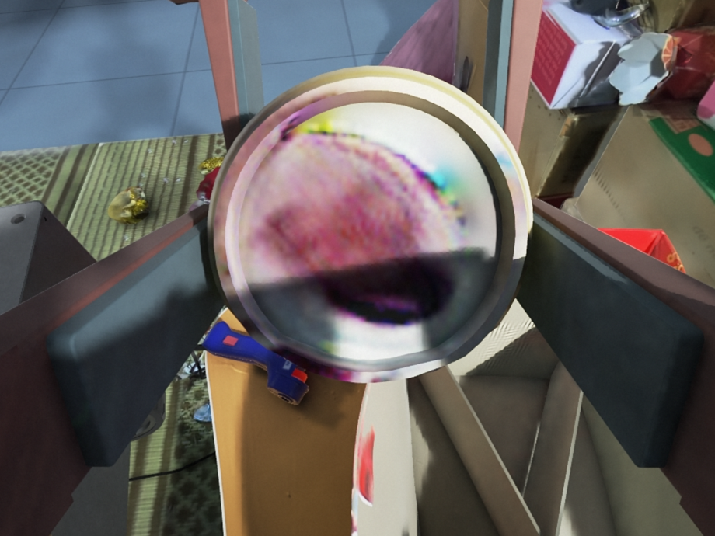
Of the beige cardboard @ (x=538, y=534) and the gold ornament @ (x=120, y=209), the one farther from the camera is the gold ornament.
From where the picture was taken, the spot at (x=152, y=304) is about 65 mm away.
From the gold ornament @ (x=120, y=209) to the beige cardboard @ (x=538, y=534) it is 924 mm.
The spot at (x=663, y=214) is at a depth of 453 mm.
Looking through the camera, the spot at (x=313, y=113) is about 73 mm away.
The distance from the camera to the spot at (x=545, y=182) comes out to 653 mm.
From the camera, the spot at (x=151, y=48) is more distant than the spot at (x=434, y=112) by 1253 mm.
